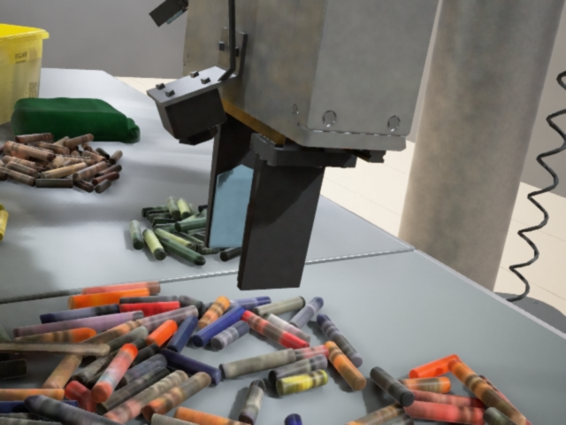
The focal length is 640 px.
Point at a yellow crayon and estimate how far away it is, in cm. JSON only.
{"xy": [296, 382], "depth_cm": 31.6}
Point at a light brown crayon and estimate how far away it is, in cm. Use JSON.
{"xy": [61, 378], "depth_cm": 29.7}
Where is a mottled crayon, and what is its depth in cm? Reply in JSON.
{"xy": [188, 390], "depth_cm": 30.1}
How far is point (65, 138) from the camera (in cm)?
68.2
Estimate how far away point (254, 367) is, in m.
0.324
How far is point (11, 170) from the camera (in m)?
0.581
